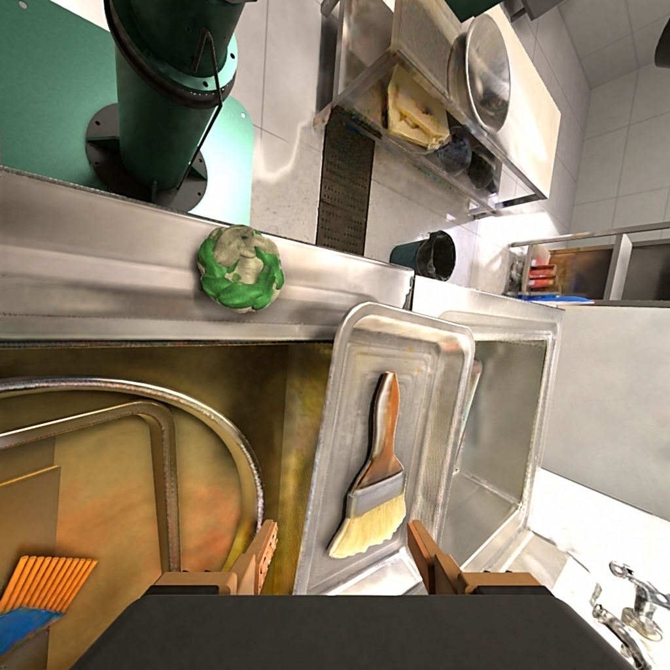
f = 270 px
[INFO] alignment offset from the gripper's centerline to the round metal basin seen at (231, 437): 4.4 inches left; 0.9 inches up
[INFO] remaining stroke from the jaw tips to the round metal basin seen at (231, 437): 5.1 inches
[INFO] point (408, 357) up/down offset (gripper frame): 4.1 inches up
[INFO] camera range to the bristle brush seen at (382, 468): 10.7 inches
[INFO] range to point (401, 445) from gripper tips: 6.7 inches
[INFO] point (408, 357) camera range: 11.6 inches
[INFO] gripper tip distance to point (345, 438): 4.0 inches
[INFO] the bristle brush seen at (382, 468) lateral displacement from the jaws: 1.7 inches right
